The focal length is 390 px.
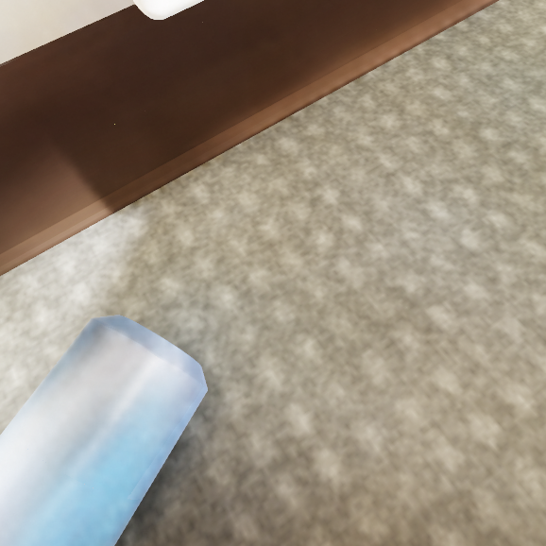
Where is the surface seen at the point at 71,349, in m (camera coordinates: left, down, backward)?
(0.088, 0.033, -0.171)

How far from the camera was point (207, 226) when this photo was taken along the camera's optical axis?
10.50 inches

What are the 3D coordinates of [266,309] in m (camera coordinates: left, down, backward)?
(0.004, 0.022, -0.236)

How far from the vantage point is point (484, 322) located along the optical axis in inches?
8.77

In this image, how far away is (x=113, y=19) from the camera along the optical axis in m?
0.194

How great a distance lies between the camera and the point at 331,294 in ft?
0.779

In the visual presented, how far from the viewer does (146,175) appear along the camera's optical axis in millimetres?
276

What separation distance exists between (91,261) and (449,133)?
0.269 metres

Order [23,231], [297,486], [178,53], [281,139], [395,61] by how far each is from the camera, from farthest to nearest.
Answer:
[395,61] > [281,139] > [23,231] > [178,53] > [297,486]

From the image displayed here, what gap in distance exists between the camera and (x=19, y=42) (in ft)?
0.596

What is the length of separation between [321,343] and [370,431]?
52 millimetres

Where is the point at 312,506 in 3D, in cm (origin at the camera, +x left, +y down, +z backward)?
(-1.9, 11.2, -18.9)

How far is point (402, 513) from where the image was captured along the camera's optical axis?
0.606 feet

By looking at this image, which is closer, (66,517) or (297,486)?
(66,517)

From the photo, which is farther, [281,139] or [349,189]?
[281,139]

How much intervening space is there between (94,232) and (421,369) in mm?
227

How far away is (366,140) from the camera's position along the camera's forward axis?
0.291 metres

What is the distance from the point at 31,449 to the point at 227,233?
0.522 feet

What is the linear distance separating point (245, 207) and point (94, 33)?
127 mm

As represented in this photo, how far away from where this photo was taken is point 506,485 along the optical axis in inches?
7.35

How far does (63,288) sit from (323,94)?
239 mm

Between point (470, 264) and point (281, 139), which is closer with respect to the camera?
point (470, 264)

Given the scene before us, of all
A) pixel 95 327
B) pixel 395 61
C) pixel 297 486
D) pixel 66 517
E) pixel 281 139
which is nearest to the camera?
pixel 66 517
